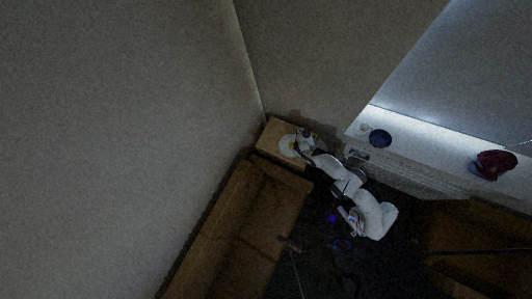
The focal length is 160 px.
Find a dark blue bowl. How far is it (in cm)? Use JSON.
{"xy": [378, 135], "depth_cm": 148.2}
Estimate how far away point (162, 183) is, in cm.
98.6
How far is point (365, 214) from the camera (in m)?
0.91
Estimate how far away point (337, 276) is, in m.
1.84
